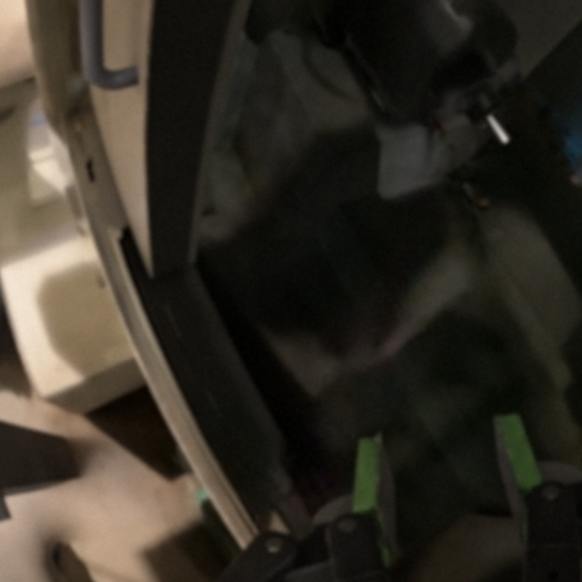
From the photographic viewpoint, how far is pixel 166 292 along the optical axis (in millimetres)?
453

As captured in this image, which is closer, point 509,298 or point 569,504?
point 569,504

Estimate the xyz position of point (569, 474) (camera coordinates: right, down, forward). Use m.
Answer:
(0.071, 0.052, 0.107)

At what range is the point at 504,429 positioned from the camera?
0.133 metres

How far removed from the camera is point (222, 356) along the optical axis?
446mm

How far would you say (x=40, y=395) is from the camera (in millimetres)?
878

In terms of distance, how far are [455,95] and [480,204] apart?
283 mm

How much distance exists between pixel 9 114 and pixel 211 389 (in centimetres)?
103.7

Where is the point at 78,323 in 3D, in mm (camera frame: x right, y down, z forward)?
(-448, 71, 944)

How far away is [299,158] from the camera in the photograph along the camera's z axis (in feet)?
1.790

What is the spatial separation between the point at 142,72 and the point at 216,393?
0.298 metres

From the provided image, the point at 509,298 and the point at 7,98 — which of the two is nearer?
the point at 509,298

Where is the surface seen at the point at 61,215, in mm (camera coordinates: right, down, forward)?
(-527, -156, 1005)

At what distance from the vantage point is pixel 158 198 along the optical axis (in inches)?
12.40

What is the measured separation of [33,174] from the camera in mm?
1015

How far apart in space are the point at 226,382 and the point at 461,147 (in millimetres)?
458

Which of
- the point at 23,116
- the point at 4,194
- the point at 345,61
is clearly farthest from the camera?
the point at 23,116

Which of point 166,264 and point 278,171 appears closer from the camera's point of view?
point 166,264

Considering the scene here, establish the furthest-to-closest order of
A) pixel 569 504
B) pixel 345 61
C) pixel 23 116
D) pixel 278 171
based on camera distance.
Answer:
pixel 23 116 > pixel 278 171 > pixel 345 61 > pixel 569 504

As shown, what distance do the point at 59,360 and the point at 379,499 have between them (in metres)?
0.936

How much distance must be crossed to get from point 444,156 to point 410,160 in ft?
0.259

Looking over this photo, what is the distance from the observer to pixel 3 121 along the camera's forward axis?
1031 millimetres

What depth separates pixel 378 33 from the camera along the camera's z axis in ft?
1.394
